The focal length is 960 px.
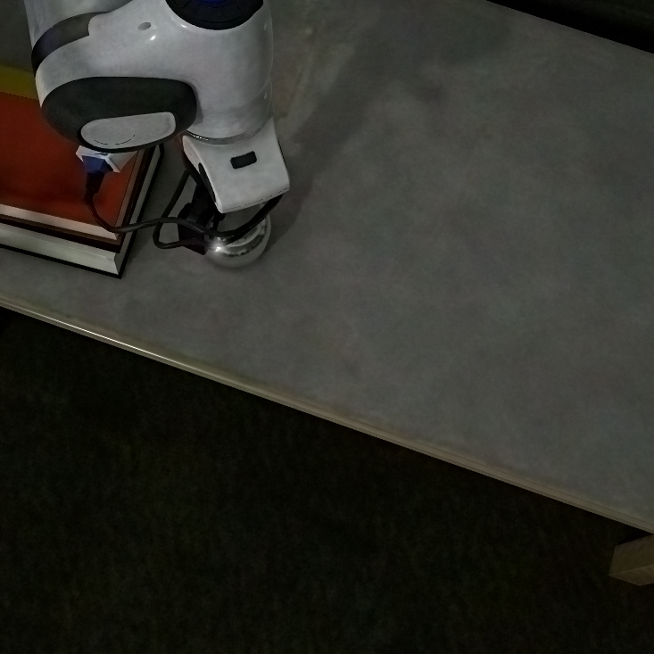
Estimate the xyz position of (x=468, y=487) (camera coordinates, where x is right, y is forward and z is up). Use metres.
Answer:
(0.211, 1.436, -0.239)

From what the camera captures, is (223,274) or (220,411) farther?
(220,411)

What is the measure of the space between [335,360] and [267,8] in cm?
42.6

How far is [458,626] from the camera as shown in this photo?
4.492 ft

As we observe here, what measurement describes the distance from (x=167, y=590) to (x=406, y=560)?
34.6 cm

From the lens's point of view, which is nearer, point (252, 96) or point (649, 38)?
point (252, 96)

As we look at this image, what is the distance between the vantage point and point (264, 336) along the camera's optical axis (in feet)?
3.350

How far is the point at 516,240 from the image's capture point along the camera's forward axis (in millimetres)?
1079

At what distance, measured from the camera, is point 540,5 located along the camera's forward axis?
4.231ft

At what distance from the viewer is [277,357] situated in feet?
3.329

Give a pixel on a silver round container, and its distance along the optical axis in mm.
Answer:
(255, 246), 1009 mm

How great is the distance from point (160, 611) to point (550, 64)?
891mm

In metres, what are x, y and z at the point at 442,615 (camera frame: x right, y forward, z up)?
(0.164, 1.373, -0.411)

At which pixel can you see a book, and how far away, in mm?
[26,239], 1001 mm

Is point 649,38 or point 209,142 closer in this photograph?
point 209,142

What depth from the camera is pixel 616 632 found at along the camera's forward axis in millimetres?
1383

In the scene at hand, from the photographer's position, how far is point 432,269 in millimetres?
1060

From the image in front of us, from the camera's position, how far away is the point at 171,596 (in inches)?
53.25

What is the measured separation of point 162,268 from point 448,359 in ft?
1.056
